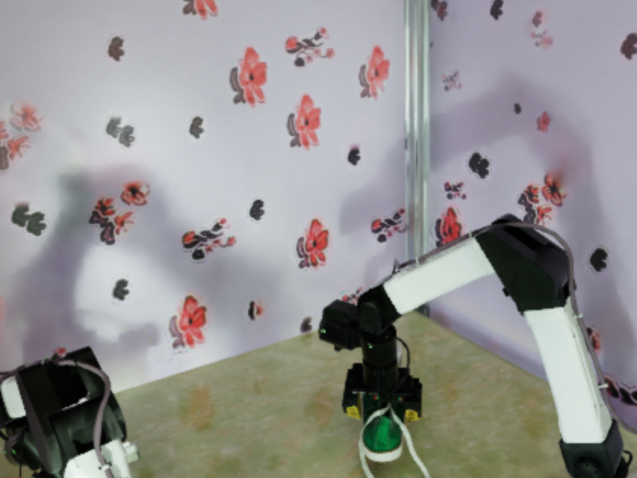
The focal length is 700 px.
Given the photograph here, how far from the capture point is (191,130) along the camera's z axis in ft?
4.530

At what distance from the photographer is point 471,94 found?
151.1 centimetres

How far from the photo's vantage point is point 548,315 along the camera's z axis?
0.937 m

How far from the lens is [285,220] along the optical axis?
5.091 ft

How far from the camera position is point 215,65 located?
4.503ft

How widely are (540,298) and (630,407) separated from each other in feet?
1.836

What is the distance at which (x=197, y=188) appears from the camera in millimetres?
1420

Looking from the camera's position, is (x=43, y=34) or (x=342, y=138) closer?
(x=43, y=34)

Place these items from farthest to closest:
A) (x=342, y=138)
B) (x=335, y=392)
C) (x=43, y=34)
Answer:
(x=342, y=138), (x=335, y=392), (x=43, y=34)

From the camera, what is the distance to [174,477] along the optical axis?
117.9cm

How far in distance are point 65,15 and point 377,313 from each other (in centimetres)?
74.8

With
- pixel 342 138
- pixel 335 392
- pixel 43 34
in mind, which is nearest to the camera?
pixel 43 34

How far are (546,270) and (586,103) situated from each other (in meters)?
0.497

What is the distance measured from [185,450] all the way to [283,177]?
1.969ft

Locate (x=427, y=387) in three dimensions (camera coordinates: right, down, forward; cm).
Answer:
(21.5, 29.6, 142.1)

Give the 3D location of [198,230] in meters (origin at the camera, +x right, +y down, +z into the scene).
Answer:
(-0.250, -0.018, 1.446)

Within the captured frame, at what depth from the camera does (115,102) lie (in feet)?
4.220

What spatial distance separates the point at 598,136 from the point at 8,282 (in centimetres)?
110.1

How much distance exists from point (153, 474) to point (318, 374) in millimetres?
422

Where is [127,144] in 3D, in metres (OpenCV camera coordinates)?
(-0.367, -0.181, 1.319)

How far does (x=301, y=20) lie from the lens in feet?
4.751

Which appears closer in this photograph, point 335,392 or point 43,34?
point 43,34
